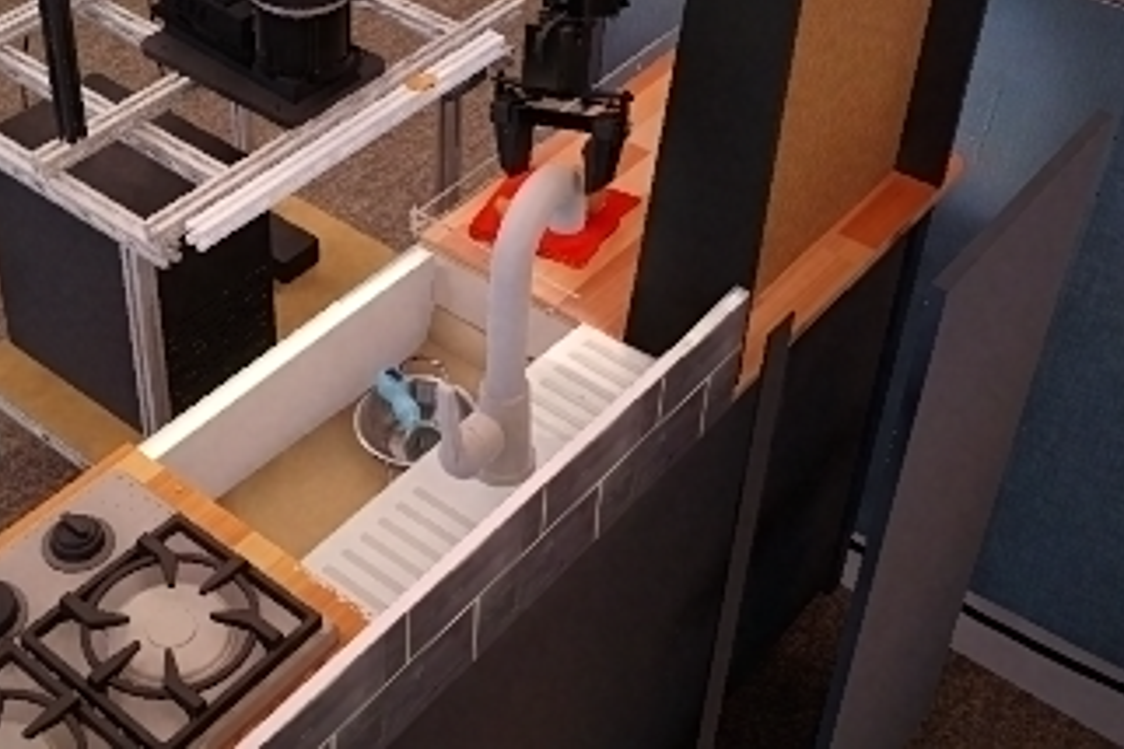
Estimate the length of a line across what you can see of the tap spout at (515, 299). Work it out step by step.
Real size: about 15.4 cm
Edges: (487, 378), (564, 164)
Apparent size = sqrt((564 - 487)^2 + (378 - 164)^2) = 227 px
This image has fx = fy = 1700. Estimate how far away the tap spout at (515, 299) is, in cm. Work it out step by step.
Depth = focal length * real size / apparent size = 1700 * 15.4 / 227 = 115.3 cm
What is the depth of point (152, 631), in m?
1.047
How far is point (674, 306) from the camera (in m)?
1.237
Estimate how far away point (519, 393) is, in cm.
113.8
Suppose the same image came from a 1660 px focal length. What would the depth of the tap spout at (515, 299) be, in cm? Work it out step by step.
Depth = focal length * real size / apparent size = 1660 * 15.4 / 227 = 112.6 cm
